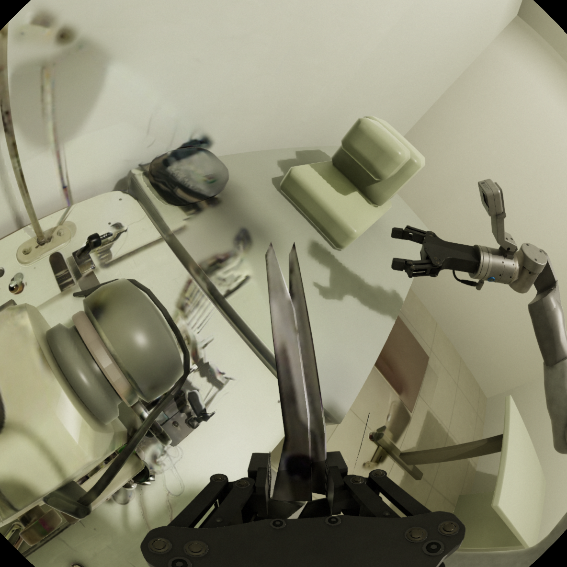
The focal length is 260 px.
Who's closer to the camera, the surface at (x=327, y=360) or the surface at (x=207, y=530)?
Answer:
The surface at (x=207, y=530).
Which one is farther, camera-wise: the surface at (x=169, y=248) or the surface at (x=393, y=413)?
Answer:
The surface at (x=393, y=413).
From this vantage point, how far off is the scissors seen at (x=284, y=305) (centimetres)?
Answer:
13.4 cm.
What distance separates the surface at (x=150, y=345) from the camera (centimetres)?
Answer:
12.8 cm.
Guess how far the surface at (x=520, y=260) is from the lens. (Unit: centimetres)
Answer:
30.1 cm.
